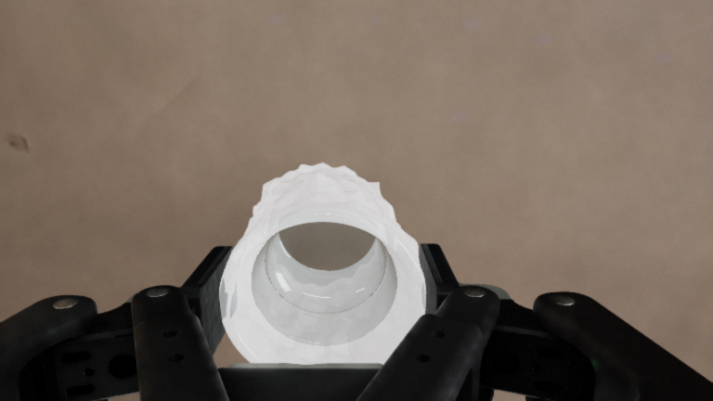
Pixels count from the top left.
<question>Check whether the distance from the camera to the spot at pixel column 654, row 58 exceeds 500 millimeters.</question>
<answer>no</answer>
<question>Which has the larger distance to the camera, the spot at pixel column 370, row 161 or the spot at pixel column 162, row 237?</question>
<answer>the spot at pixel column 162, row 237</answer>
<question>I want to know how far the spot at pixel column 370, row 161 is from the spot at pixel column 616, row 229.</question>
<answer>roughly 127 millimeters</answer>
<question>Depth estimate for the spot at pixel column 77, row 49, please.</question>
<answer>roughly 280 millimeters</answer>
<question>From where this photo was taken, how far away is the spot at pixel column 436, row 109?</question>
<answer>roughly 254 millimeters</answer>
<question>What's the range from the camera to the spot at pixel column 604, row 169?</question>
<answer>roughly 249 millimeters</answer>
